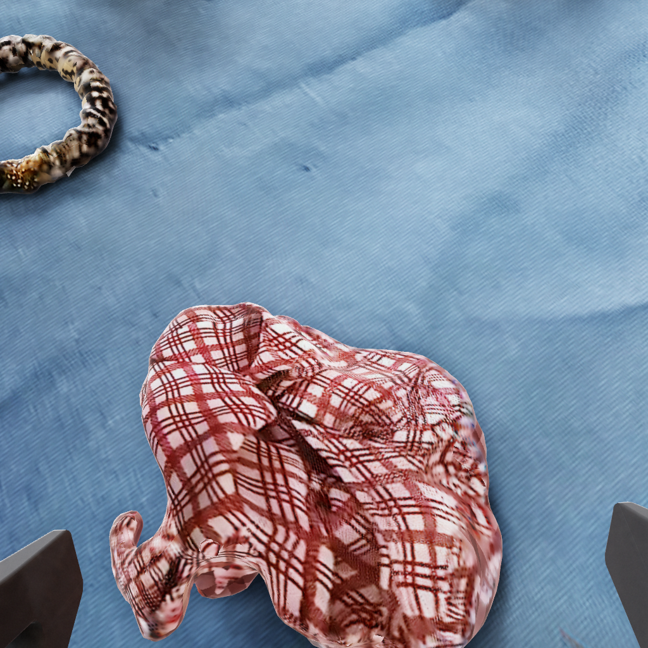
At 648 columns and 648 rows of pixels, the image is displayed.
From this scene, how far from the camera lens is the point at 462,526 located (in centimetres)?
12.6

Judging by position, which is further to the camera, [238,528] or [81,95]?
[81,95]

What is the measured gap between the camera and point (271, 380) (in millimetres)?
125

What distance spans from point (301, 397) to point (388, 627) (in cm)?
5.0

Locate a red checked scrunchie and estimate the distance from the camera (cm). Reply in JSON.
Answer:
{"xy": [310, 459], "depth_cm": 12.2}

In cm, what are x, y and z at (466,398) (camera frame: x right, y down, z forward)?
(3.6, 1.9, 13.9)

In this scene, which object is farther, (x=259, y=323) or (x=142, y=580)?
(x=259, y=323)

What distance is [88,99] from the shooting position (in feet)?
0.620

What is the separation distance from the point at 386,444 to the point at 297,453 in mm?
21

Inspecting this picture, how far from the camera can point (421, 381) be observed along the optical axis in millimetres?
138

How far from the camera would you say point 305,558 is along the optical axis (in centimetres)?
11.2

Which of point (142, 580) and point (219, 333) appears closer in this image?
point (142, 580)

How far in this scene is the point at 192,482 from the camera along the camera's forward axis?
0.356 ft

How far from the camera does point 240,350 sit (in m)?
0.128

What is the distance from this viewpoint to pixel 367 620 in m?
0.109

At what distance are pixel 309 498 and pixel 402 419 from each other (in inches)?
1.10

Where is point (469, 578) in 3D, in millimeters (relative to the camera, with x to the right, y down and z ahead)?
(31, 54, 118)

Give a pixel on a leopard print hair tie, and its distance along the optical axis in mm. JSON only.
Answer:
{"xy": [91, 145], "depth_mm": 186}

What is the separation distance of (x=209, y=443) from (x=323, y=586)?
0.037 metres
